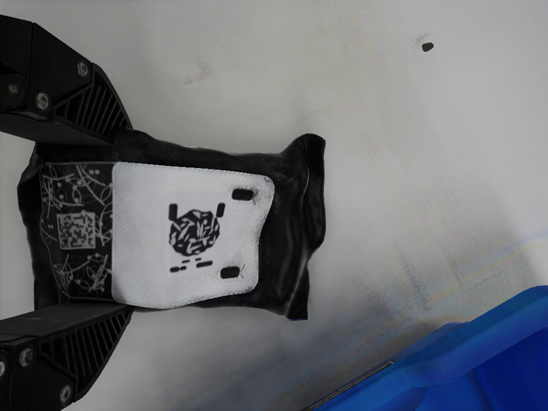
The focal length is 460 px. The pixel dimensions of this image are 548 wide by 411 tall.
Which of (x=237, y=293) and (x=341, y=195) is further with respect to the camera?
(x=341, y=195)

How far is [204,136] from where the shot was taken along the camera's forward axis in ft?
0.765

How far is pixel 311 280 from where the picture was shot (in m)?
0.240

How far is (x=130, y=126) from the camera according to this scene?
176 millimetres

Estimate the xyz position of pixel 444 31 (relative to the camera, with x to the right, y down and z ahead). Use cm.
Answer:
(9.8, -10.1, 26.5)

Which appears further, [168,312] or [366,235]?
[366,235]

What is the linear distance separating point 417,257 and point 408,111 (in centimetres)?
8.2

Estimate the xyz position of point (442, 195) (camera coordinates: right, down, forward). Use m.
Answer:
(0.095, -0.006, 0.259)

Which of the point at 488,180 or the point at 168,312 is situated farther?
the point at 488,180

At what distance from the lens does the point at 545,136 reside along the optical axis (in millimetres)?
275

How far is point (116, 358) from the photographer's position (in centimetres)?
21.9

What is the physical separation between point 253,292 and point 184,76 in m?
0.115

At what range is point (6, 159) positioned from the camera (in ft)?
0.701

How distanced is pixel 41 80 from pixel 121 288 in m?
0.084

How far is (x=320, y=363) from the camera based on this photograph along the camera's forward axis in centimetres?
23.9

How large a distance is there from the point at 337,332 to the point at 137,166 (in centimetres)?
14.0

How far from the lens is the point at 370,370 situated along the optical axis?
23.0 cm
